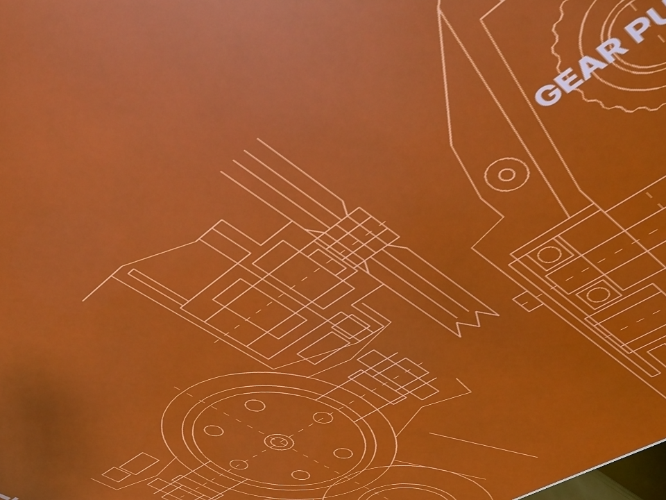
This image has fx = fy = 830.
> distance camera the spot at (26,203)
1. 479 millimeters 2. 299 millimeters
2. 299 millimeters
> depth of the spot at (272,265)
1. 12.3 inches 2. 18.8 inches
1. 12.3 inches
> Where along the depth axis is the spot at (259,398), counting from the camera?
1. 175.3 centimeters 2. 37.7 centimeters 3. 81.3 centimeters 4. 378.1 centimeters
2. 37.7 centimeters
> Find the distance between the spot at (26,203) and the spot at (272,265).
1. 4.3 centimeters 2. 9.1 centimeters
2. 9.1 centimeters
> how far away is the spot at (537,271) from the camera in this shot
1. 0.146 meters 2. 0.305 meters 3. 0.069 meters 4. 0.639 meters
2. 0.305 meters
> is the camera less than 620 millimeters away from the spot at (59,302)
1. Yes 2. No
1. Yes
